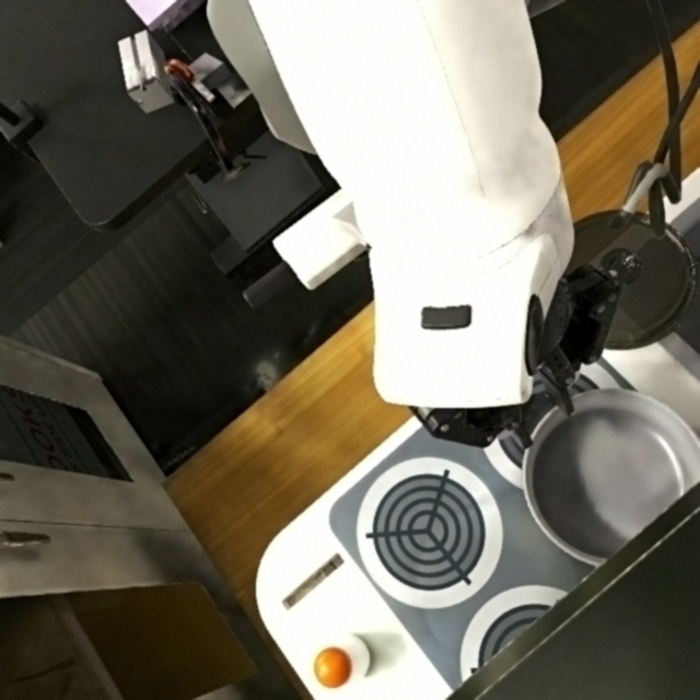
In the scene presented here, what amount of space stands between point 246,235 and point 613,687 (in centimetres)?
141.4

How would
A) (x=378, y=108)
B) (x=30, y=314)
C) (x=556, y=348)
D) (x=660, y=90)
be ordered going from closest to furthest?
1. (x=378, y=108)
2. (x=556, y=348)
3. (x=660, y=90)
4. (x=30, y=314)

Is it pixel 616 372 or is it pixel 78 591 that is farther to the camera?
pixel 78 591

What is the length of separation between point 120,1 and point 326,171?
565mm

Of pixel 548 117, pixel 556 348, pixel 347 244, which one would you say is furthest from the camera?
pixel 548 117

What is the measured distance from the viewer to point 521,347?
0.950ft

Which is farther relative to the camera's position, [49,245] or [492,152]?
[49,245]

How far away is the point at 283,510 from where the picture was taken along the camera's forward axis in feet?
3.80

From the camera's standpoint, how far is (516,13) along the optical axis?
0.24 metres

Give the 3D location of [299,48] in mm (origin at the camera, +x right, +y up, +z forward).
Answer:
(-16, 93, 229)

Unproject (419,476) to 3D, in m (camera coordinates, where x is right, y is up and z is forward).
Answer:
(0.057, -0.103, 0.608)

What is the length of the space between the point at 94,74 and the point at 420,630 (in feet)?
2.69

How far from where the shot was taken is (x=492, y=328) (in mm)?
295

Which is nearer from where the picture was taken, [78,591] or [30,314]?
[78,591]

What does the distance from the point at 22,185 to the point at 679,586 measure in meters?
1.99

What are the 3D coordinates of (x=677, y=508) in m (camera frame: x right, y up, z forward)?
(0.162, -0.078, 0.367)

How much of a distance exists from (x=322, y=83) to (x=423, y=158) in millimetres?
42

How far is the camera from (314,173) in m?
1.48

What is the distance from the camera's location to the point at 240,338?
5.377 ft

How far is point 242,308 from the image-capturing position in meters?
1.66

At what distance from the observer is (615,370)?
59.0cm

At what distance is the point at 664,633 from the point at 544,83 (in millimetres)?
1576

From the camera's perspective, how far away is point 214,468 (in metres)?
1.21
